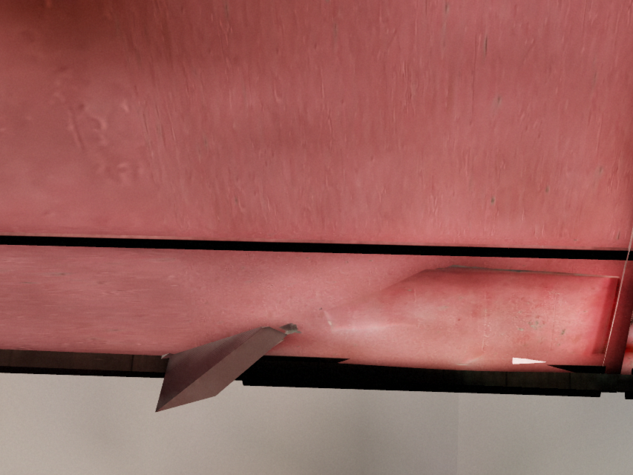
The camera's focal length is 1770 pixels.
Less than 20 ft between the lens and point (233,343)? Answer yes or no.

yes

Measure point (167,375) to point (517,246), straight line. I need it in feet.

3.5 ft

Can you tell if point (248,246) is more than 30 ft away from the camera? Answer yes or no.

no

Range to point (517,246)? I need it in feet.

13.2 ft

